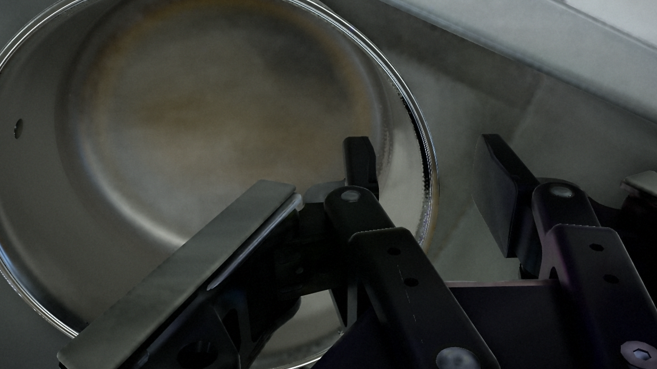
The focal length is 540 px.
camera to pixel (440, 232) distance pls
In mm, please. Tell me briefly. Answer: Pixel (440, 232) has a depth from the camera of 233 millimeters.
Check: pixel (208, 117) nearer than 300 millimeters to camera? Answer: yes
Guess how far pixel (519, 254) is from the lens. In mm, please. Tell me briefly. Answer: The distance between the lens and pixel (519, 254) is 136 millimeters.
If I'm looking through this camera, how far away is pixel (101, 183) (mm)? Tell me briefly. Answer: The photo places pixel (101, 183) at a depth of 210 millimeters.
